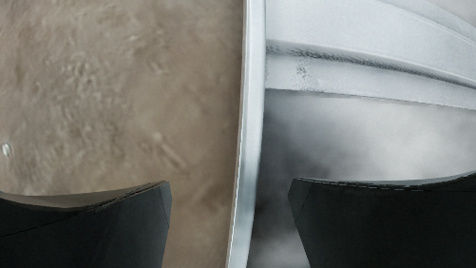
Tell me whether the spot at 464,76 is left or right of the end effector. Answer in JSON.
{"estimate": "right"}
Measured only along the gripper's pointing direction, how far away from the fingertips is the spot at 464,76 (cm)? Answer in JSON.
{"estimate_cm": 4.0}
How far do I shift left or right to line up with the spot at 224,173 (cm)? Answer in JSON. Use signs: + is right.
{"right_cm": -0.1}
Up or down, in the image from the gripper's camera, to point the fingers at the spot at 464,76? Answer in JSON.
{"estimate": "up"}
